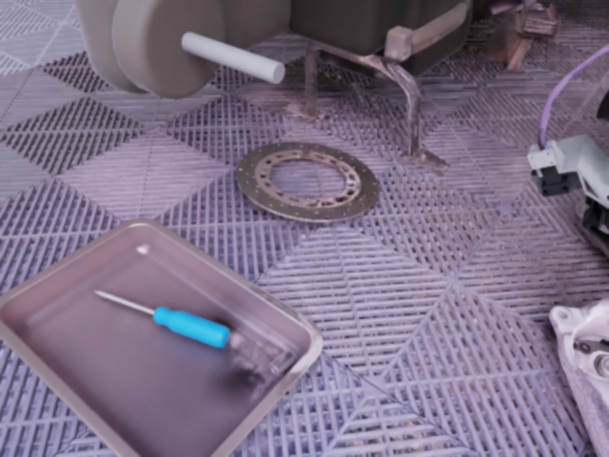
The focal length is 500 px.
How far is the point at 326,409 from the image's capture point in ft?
1.730

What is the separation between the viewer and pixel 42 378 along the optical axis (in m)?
0.474

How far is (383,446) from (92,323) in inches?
13.86

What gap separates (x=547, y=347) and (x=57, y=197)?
711mm

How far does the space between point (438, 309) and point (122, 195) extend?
49.8 centimetres

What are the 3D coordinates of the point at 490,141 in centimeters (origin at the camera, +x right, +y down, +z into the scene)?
(35.2, -16.5, 93.8)

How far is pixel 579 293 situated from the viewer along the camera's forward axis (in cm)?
64.6

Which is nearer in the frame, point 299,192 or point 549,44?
point 299,192

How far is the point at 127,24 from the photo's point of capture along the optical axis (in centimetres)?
51.3

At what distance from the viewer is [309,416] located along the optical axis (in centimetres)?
50.4

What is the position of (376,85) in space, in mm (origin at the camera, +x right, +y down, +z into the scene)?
(159, -317, 1096)

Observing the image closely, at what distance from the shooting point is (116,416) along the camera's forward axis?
0.493 m

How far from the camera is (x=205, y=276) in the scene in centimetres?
61.3

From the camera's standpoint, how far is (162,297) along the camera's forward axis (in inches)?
24.00

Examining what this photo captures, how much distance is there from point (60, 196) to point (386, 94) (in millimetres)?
668

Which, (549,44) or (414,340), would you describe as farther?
(549,44)

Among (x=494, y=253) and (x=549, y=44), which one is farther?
(x=549, y=44)
